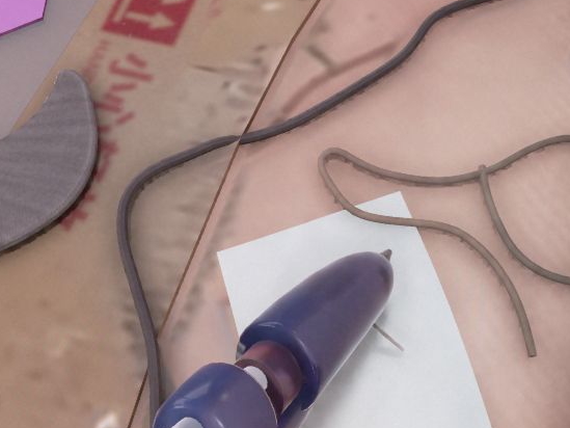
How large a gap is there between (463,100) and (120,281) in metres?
0.159

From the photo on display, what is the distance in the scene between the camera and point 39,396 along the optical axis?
0.264m

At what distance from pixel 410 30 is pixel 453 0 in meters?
0.027

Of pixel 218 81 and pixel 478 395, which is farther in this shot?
pixel 218 81

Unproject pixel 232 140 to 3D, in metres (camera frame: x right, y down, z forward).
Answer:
(-0.021, -0.029, 0.311)

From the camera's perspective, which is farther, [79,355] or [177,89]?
[177,89]

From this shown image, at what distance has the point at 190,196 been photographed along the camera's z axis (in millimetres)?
300

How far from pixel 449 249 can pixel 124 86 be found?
15.1 cm

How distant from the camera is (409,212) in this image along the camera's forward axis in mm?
300

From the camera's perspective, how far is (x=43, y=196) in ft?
0.963

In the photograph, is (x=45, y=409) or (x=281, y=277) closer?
(x=45, y=409)

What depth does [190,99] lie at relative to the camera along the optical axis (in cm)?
32.3

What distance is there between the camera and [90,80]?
1.081 ft

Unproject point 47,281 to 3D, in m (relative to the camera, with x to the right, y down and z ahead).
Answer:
(-0.088, 0.025, 0.284)

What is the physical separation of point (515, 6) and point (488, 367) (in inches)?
6.68

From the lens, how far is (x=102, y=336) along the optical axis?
274 mm

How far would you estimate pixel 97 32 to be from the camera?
1.123ft
